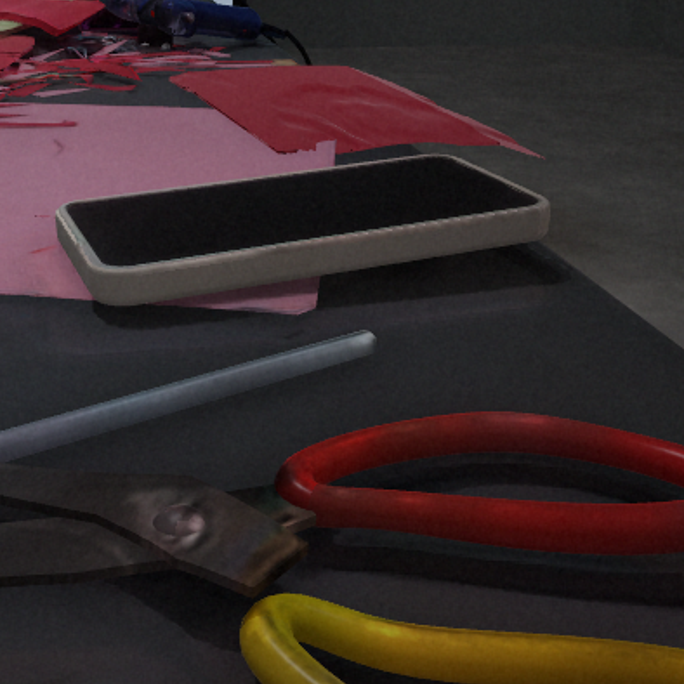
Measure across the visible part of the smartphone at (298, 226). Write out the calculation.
True size: about 17.2 cm
Opposite edges: (69, 257), (541, 194)
Size in pixels = sqrt((541 - 69)^2 + (257 - 194)^2) = 476 px
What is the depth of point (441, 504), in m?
0.214
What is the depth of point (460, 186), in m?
0.396
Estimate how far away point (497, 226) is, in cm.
36.4
